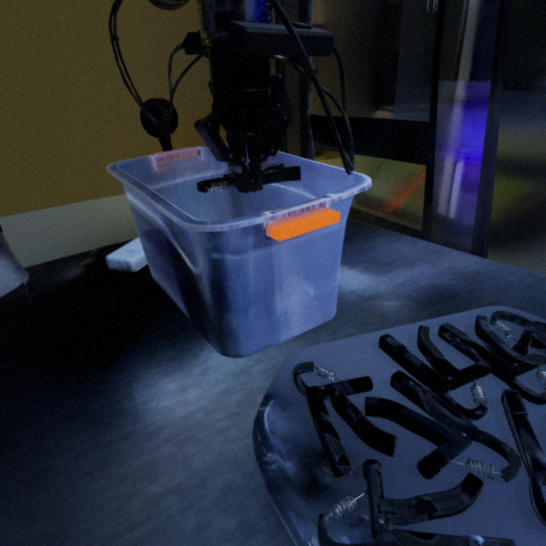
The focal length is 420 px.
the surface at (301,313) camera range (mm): 589
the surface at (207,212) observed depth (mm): 829
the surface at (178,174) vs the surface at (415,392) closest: surface at (415,392)
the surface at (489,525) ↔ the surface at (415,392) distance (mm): 140
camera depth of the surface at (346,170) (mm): 468
